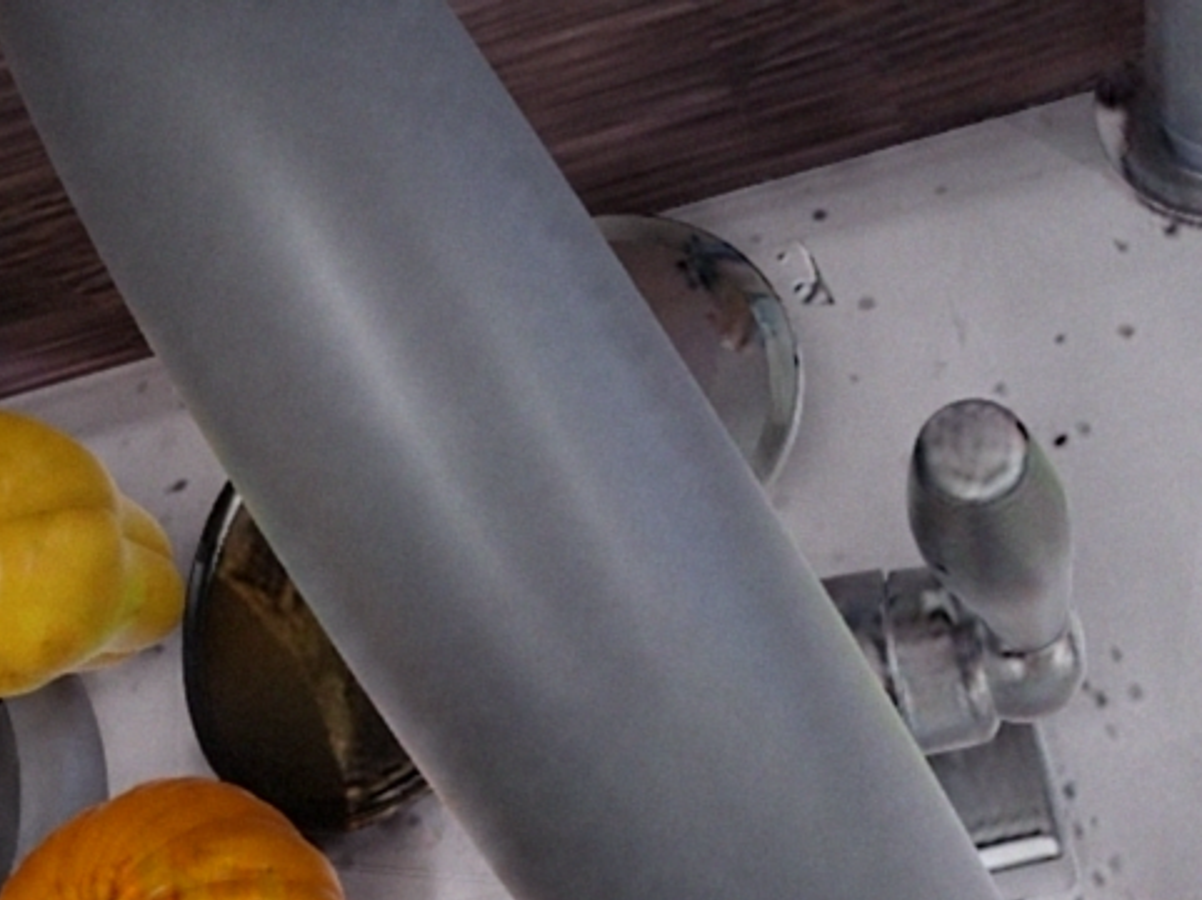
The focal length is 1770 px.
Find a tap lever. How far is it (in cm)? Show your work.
Pixel: (1003, 546)
Opposite edges: (924, 564), (1066, 493)
Apparent size = √((1066 - 924)² + (564 - 493)²) = 159 px
Real size ≈ 2.0 cm
Depth = focal length × real size / apparent size = 1770 × 2.0 / 159 = 22.3 cm
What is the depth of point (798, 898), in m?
0.08
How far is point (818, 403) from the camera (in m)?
0.34
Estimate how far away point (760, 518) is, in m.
0.08
